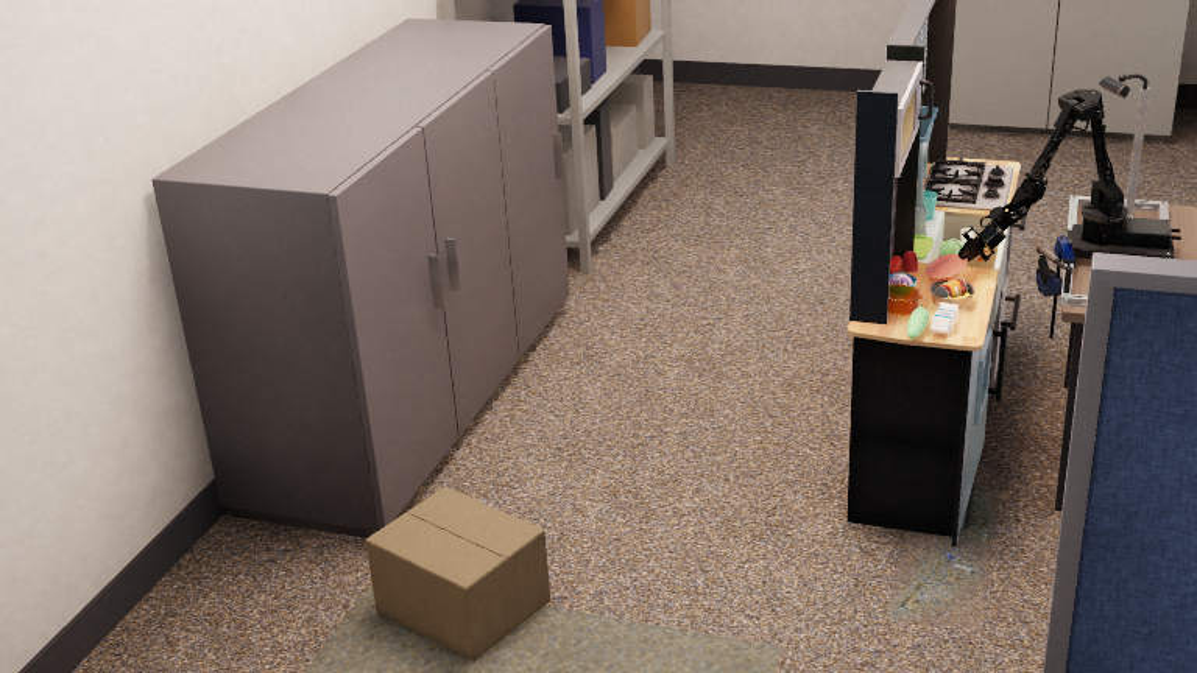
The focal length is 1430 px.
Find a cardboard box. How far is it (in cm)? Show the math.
Location: (469, 567)
Edges: (381, 529), (537, 610)
Size in the image = √((537 − 381)² + (610 − 529)²) = 176 px
Physical size ≈ 38.3 cm
Depth = focal length × physical size / size in the image = 1430 × 38.3 / 176 = 311.2 cm
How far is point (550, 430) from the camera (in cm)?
381.8
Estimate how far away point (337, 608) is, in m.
3.192
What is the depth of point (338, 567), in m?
3.325
